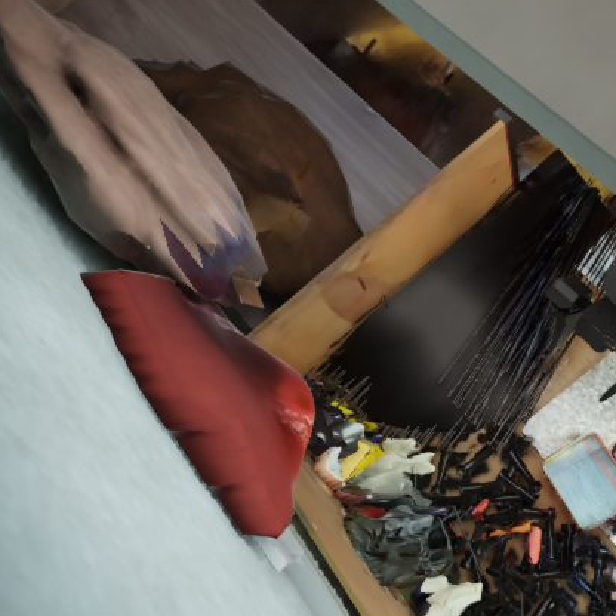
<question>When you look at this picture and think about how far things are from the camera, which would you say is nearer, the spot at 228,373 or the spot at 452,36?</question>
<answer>the spot at 452,36</answer>
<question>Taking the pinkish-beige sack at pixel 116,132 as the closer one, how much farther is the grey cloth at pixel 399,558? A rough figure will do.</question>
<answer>19 centimetres</answer>
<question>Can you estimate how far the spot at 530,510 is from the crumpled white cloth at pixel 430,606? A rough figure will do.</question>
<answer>21 centimetres</answer>
